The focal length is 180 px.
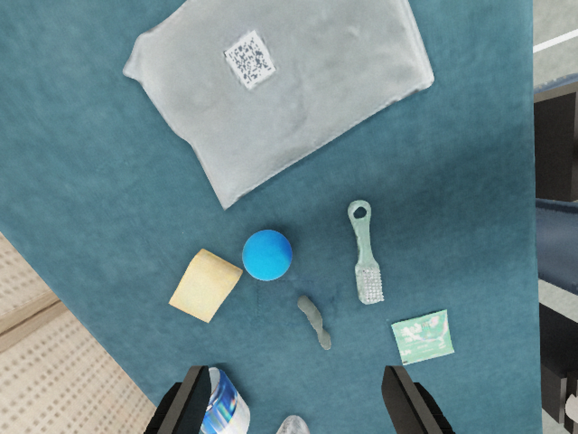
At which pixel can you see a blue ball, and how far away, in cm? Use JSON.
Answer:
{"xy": [264, 247], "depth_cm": 20.0}

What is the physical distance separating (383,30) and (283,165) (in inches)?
6.51

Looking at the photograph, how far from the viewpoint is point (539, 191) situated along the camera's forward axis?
0.876 feet

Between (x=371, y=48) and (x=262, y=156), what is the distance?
0.156m

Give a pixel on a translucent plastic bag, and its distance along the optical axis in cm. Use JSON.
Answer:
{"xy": [305, 56], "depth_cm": 17.8}

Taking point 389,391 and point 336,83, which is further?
point 336,83

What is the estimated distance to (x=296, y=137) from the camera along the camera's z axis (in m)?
0.204

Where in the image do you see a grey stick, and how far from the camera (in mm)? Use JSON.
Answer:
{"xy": [312, 310], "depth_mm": 268}

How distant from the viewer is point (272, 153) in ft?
0.682

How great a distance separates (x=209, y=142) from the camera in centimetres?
20.7

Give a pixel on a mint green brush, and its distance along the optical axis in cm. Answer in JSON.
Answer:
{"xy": [367, 296], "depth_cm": 26.2}

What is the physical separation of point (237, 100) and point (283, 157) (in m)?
0.076

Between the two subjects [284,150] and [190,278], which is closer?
[284,150]

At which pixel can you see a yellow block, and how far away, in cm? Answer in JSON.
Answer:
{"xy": [204, 277], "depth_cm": 24.5}

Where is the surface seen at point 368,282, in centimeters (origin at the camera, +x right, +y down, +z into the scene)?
(11.6, 9.5, 25.5)

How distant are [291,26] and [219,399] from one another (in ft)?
1.643

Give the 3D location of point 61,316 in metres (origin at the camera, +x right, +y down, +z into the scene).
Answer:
(-0.613, 0.269, 0.473)

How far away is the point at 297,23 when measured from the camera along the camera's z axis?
17.3 centimetres

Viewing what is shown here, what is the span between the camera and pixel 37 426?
0.382m

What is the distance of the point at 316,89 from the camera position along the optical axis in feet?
0.609

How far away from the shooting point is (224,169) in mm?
213

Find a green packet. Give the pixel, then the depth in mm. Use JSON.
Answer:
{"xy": [433, 329], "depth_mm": 290}

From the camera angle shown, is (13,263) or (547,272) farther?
(13,263)
